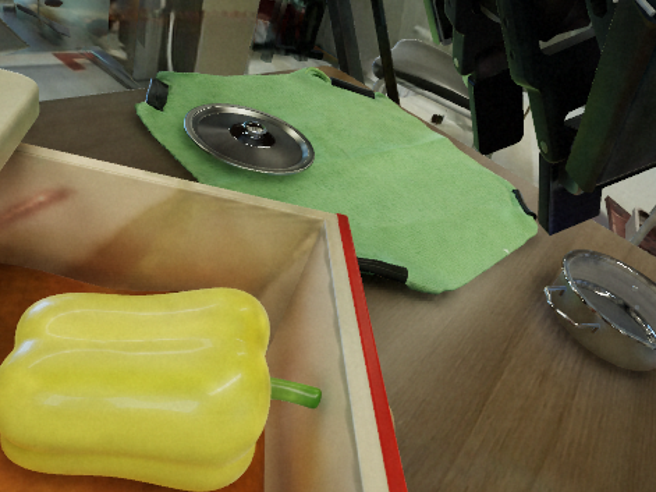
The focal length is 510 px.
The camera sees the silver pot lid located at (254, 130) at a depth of 38.2 cm.
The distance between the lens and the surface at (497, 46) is 19.4 cm.
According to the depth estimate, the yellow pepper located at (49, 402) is 10.6 cm from the camera.
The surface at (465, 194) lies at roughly 44.7 cm from the camera.
